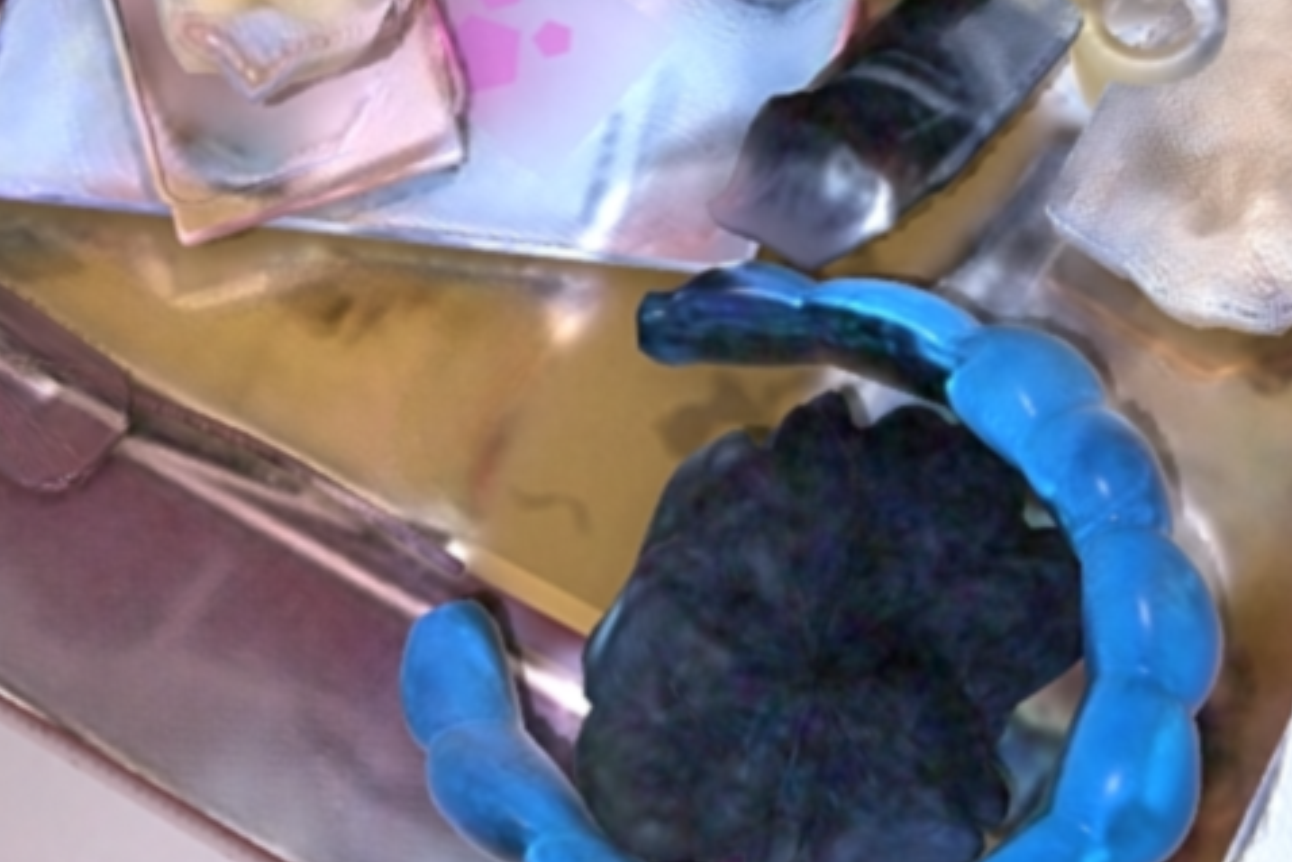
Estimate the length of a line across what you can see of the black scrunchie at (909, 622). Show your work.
True size ≈ 8.9 cm
Edges: (635, 562), (999, 737)
Apparent size = √((999 - 635)² + (737 - 562)²) = 404 px
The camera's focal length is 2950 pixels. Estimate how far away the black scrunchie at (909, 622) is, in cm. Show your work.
Depth = focal length · true size / apparent size = 2950 · 8.9 / 404 = 65.0 cm
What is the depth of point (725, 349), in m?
0.68
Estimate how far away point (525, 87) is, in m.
0.73
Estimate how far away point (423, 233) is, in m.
0.71
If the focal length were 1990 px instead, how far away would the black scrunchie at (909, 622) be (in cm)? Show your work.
Depth = focal length · true size / apparent size = 1990 · 8.9 / 404 = 43.8 cm
